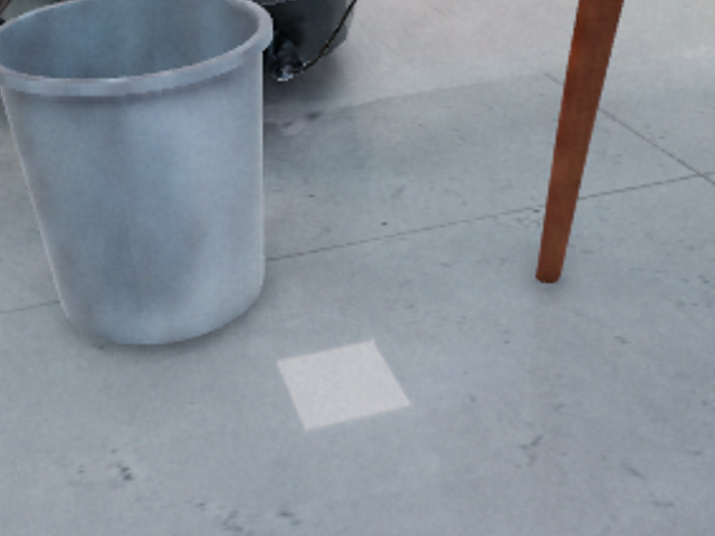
Comparing how far the gray trash bin located at <112, 92> and pixel <655, 180> are from the camera, the farther is pixel <655, 180>.
From where the picture was taken, pixel <24, 82> is about 62 cm away.
Out of pixel <274, 115> and pixel <594, 228>, the one further from the camera is pixel <274, 115>.
From where the picture was taken, pixel <324, 193> is about 97 cm away.
Between pixel <529, 304> and pixel <678, 524>, the one lying at greater depth is pixel <529, 304>.
The 3D distance between pixel <324, 193> and the gray trash bin located at <112, 92> comes to 39 cm.
